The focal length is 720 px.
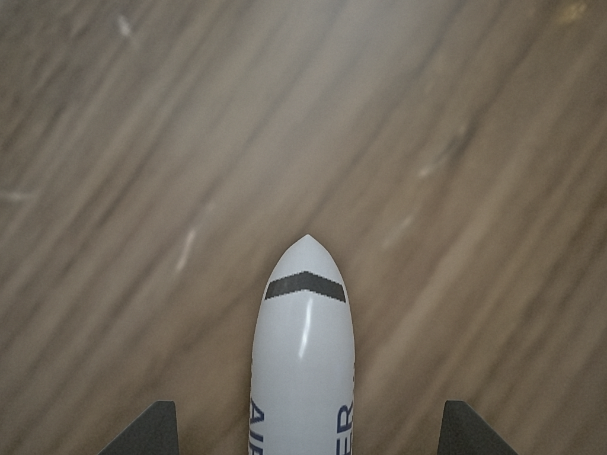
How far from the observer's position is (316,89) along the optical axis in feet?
0.47

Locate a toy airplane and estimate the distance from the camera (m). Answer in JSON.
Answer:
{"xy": [312, 423], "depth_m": 0.119}

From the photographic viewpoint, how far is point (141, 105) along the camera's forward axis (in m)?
0.14

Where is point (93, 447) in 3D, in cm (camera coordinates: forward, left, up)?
(14.4, 4.2, -4.4)

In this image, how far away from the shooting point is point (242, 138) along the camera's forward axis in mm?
145

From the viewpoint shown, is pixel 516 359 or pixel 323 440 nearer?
pixel 323 440

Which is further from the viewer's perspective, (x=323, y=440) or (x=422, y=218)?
(x=422, y=218)

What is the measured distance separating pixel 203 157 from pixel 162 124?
0.01m

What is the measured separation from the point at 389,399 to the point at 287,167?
0.05 metres

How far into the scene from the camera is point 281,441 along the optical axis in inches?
4.71

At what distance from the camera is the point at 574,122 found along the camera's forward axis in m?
0.14

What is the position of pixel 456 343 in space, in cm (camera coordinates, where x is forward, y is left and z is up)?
(14.3, -3.0, -2.3)

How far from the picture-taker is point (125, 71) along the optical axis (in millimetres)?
145

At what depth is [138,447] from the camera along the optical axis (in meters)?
0.09

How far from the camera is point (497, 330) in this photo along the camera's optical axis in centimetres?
14.3

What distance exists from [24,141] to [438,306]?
8.9 cm

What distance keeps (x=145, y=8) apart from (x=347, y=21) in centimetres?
4.1
